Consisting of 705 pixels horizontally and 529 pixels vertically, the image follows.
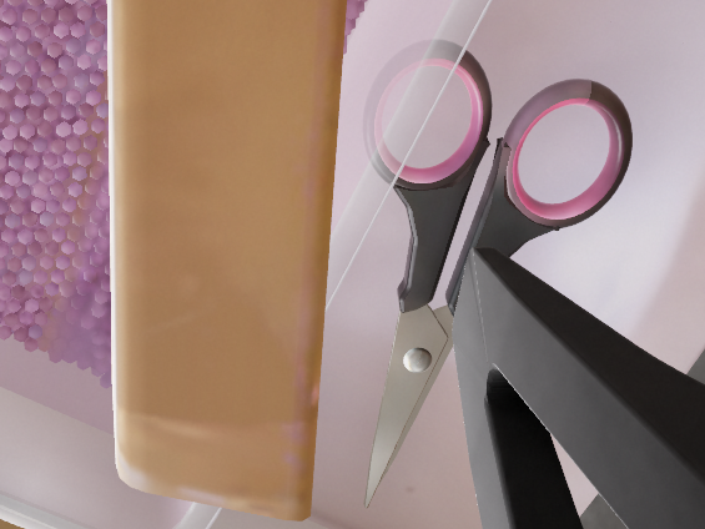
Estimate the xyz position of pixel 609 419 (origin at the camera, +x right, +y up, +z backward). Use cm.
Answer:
(2.1, -1.2, -8.1)

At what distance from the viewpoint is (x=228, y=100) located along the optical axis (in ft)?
0.446

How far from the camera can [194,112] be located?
0.136m

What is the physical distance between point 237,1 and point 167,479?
0.078m

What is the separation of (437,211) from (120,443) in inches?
3.78

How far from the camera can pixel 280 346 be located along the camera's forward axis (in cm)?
15.1

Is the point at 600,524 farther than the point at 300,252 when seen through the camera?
Yes

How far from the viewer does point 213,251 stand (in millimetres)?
145

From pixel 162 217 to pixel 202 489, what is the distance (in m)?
0.048

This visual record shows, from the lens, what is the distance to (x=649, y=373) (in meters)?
0.084

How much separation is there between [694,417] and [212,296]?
0.280ft

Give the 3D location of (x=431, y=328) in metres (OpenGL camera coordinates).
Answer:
(0.019, -0.015, -0.237)

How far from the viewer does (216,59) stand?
134 mm

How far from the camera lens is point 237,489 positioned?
0.161 m

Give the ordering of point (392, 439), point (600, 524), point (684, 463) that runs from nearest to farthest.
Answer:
point (684, 463), point (392, 439), point (600, 524)

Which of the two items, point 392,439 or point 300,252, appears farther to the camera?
point 392,439

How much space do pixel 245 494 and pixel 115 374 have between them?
0.096 feet

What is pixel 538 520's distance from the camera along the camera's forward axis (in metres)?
0.104

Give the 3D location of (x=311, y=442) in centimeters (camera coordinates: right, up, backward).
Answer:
(-0.7, -2.9, -15.9)

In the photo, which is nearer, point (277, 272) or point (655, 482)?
point (655, 482)

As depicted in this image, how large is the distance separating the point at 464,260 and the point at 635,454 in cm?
15.3

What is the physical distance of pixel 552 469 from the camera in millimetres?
107

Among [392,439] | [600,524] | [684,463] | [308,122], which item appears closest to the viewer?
[684,463]
